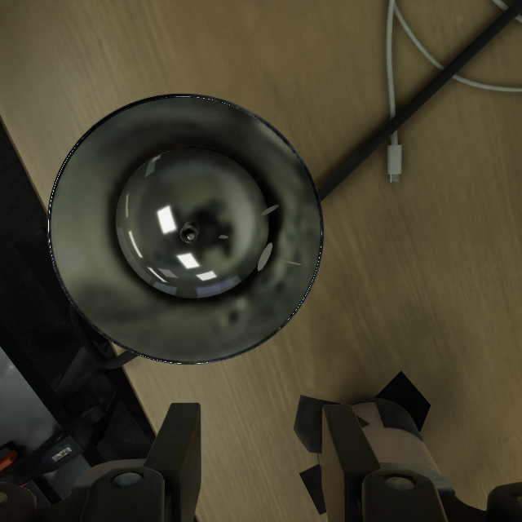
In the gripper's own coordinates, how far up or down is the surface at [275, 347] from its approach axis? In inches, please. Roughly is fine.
Down: 2 inches

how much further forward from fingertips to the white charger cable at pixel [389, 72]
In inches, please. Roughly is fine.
11 inches

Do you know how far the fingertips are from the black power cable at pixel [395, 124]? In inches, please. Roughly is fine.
12 inches

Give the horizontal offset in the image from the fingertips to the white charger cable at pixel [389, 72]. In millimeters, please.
Right: 94 millimeters

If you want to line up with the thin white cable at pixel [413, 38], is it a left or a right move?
Right

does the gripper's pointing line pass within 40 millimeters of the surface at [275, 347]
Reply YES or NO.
NO

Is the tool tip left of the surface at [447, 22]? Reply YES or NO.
YES

